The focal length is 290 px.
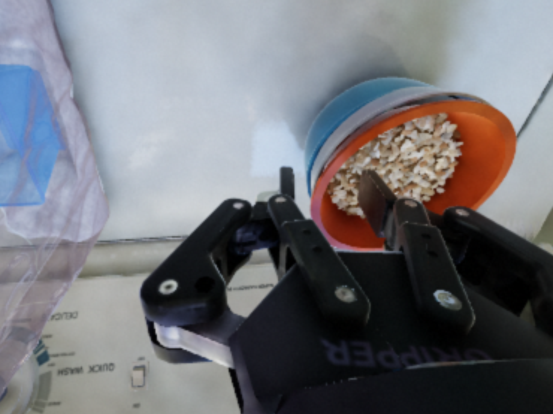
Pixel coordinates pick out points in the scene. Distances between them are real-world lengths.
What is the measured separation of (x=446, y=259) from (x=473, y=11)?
0.176 m

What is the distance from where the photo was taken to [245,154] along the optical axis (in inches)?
8.79

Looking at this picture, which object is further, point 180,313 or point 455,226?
point 455,226

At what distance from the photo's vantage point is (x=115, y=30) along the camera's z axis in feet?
0.499

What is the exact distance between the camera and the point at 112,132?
0.196 metres

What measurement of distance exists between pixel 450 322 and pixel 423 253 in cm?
2.4

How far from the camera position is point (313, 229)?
0.332 ft

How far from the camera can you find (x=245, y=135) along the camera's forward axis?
211 mm

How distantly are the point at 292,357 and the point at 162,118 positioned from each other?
0.179 meters

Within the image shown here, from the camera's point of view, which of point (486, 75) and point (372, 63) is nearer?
point (372, 63)

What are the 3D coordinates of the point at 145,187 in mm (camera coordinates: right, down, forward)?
(-111, -17, 235)

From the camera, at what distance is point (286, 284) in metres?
0.089

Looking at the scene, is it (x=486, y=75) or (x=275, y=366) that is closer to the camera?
(x=275, y=366)

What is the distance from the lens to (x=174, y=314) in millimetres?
79

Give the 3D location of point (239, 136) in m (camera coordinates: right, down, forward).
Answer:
(-0.029, -0.054, 0.211)

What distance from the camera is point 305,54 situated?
17.6 centimetres

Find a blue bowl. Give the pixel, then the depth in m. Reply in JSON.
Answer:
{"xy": [338, 117], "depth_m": 0.169}
